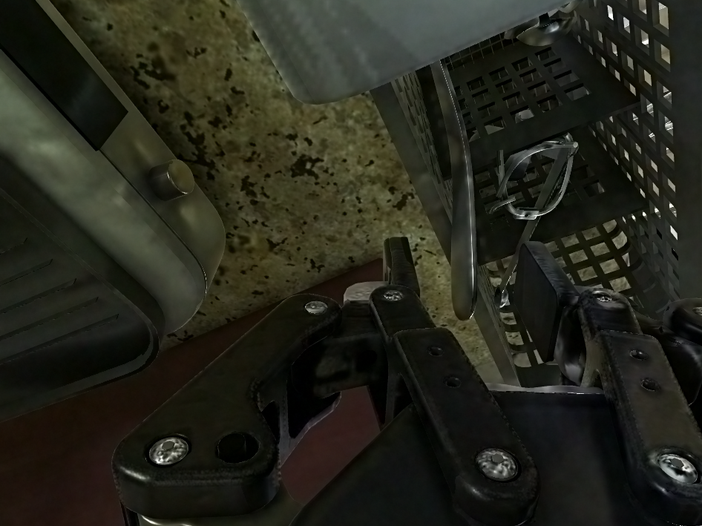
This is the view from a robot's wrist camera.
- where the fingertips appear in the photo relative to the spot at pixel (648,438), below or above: Above
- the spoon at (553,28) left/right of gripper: Right
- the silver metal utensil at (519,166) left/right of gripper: Right
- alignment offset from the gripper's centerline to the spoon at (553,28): Right: 0.052 m; up: 0.067 m
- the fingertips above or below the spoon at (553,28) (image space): Below
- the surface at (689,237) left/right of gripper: Right
